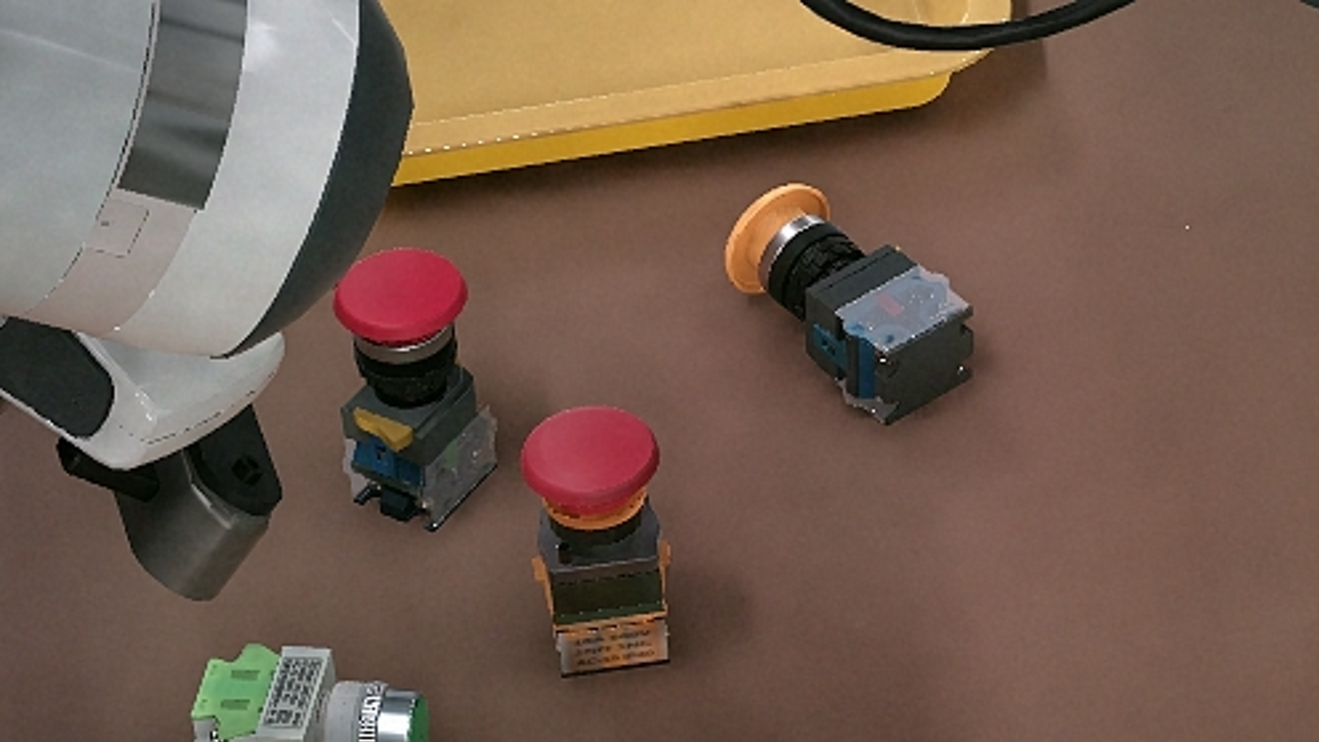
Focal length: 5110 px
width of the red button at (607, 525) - 0.04 metres
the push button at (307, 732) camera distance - 1.41 metres
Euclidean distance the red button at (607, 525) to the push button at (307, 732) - 0.10 metres
